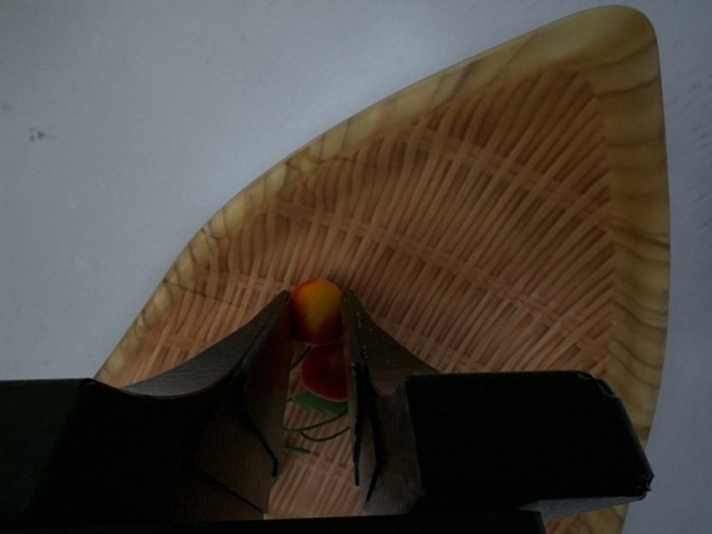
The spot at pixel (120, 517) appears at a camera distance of forty-three millimetres.
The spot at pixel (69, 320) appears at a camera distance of two hundred six millimetres.
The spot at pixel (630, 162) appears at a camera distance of one hundred three millimetres.
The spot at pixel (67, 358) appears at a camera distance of two hundred eleven millimetres.
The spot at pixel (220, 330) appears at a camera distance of one hundred seventy-one millimetres.
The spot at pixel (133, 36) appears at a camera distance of one hundred seventy-four millimetres.
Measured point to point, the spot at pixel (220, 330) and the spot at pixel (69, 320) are ninety-six millimetres apart.
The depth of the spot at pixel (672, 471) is one hundred ninety millimetres.
